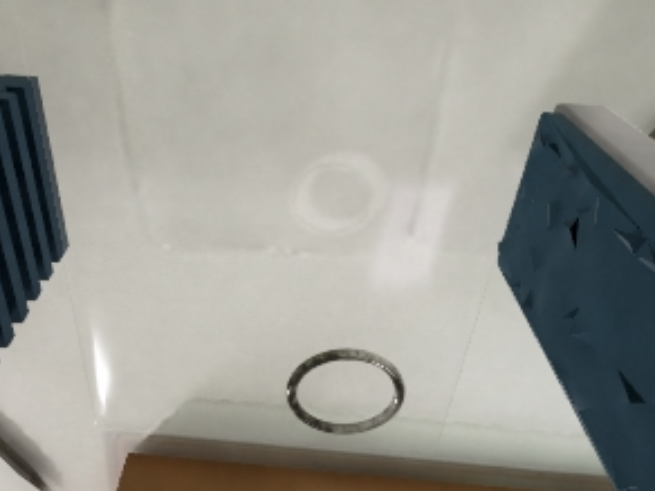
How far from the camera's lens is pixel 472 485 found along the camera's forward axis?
0.186m

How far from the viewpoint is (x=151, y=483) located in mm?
168

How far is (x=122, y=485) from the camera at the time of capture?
0.544 ft

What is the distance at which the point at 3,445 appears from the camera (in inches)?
6.62

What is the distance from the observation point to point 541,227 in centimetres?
6.8

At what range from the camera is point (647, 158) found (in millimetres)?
57

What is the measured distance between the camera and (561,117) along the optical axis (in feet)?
0.219

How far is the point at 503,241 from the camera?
3.04 inches
